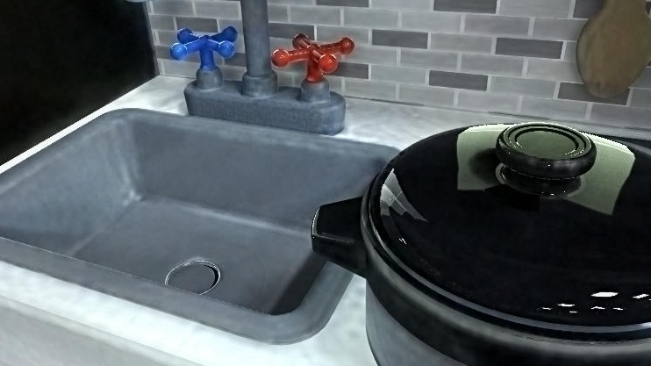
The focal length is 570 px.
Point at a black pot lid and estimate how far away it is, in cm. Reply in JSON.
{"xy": [550, 248], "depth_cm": 16.4}
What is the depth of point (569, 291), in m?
0.15
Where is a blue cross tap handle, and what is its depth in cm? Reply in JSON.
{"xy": [207, 43], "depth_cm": 41.9}
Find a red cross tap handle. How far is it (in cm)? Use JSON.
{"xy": [316, 58], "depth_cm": 37.9}
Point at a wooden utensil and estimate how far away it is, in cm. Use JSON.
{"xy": [600, 61], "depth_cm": 36.6}
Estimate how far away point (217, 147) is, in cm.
42.6
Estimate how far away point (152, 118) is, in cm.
44.4
